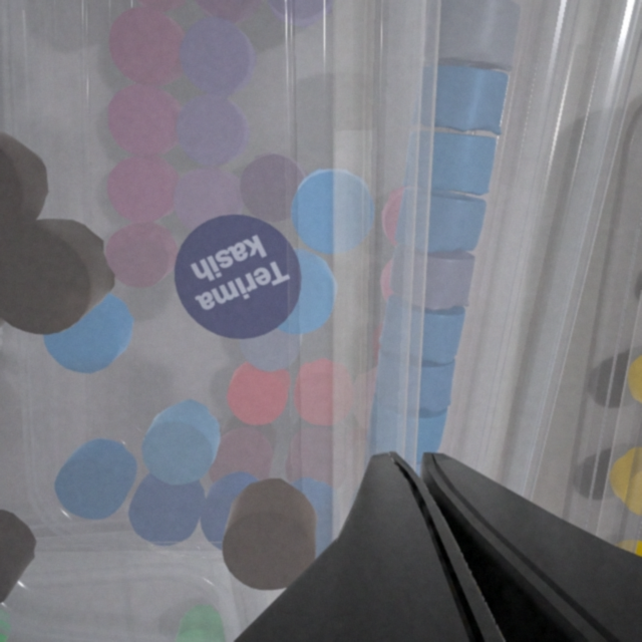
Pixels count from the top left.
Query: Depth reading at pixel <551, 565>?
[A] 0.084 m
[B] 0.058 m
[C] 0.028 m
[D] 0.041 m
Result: D
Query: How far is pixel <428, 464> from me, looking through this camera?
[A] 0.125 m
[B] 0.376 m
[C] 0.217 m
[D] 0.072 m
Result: D
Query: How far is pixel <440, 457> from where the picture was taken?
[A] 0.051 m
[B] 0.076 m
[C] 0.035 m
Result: B
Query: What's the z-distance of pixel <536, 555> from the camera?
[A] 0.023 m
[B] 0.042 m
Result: B
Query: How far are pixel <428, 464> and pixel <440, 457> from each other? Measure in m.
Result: 0.005 m
